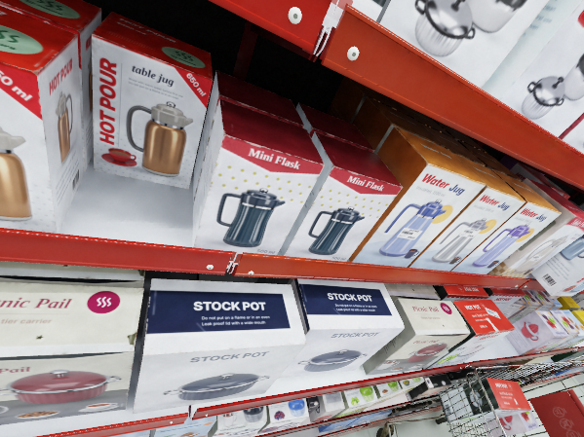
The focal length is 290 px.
(1) Which object, the surface at (524,273) or the surface at (508,301), has more distance to the camera?
Solution: surface at (508,301)
(2) From the camera's point of view, which is nearer: the water jug box at (442,252) or the surface at (393,156)?
Solution: surface at (393,156)
(3) Give me the direct distance from the water jug box at (442,252) to the surface at (291,416). I need it in centimeters. Leave out the unit.
Solution: 62.2
(4) How far away does the surface at (58,197) sit from the point where this was shot? I need it in centimeters. Leave out the unit.
Solution: 36.7
(5) Which one is deeper in the image, the surface at (49,225) or the surface at (291,416)?
Solution: surface at (291,416)
(6) From this vantage point, how far off is the surface at (101,309)? I need it in centimeters. Leave out the unit.
Solution: 42.8
